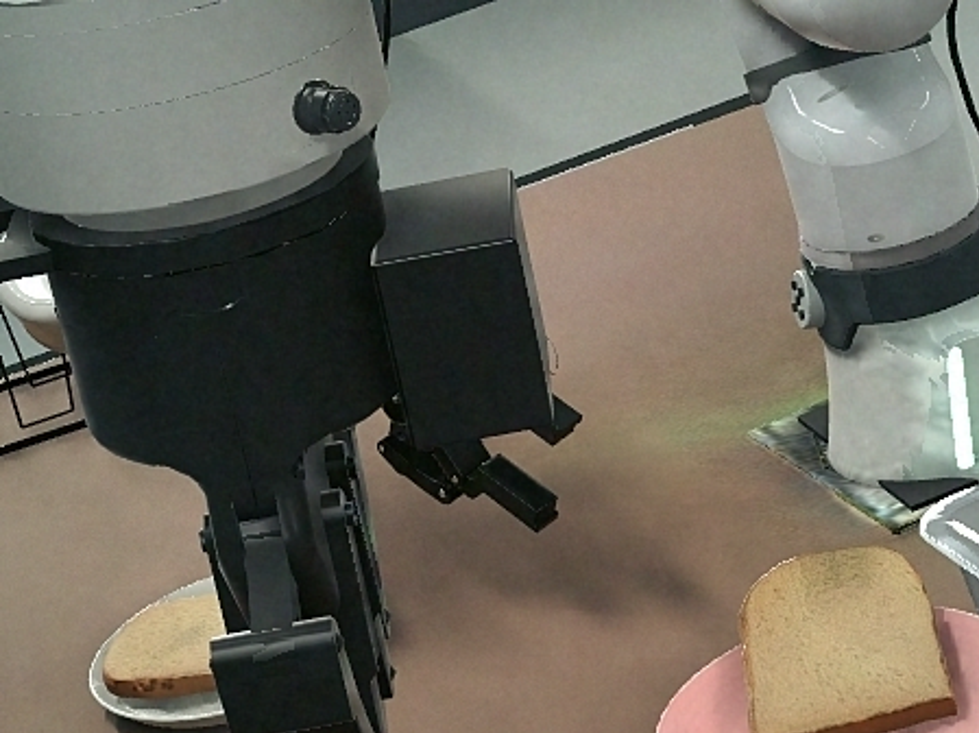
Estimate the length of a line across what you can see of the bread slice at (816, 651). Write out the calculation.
Real size ≈ 10.7 cm
Edges: (743, 670), (937, 622)
Apparent size = √((937 - 743)² + (670 - 622)²) = 200 px
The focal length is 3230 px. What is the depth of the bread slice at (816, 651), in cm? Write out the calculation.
Distance = focal length · real size / apparent size = 3230 · 10.7 / 200 = 172.8 cm
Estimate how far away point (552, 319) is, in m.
2.34
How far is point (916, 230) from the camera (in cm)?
190.1
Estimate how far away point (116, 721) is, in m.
1.95
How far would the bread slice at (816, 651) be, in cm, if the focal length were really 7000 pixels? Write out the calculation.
Distance = focal length · real size / apparent size = 7000 · 10.7 / 200 = 374.5 cm
